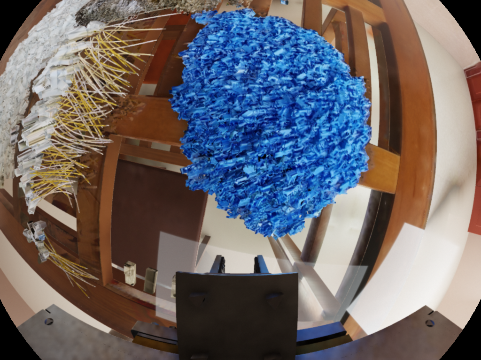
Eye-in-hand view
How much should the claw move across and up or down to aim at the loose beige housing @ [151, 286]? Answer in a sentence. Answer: The in-plane displacement between the gripper axis and the loose beige housing @ [151, 286] amounts to 9.2 cm to the left and 4.0 cm down.
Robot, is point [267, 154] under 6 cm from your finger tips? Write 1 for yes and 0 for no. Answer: 0
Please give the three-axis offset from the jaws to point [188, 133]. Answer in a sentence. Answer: Measured from the fingertips in the gripper frame, point [188, 133] lies 4.4 cm to the left, 11.2 cm up and 1.7 cm forward.
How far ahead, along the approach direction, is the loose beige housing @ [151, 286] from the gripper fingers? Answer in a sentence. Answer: In the gripper's forward direction, the gap from the tips to the loose beige housing @ [151, 286] measures 1.5 cm.
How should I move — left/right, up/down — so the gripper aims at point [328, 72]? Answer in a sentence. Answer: Relative to where the gripper currently aims, point [328, 72] lies 8.6 cm to the right and 17.6 cm up.
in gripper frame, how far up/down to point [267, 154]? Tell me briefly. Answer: Move the gripper 9.3 cm up.
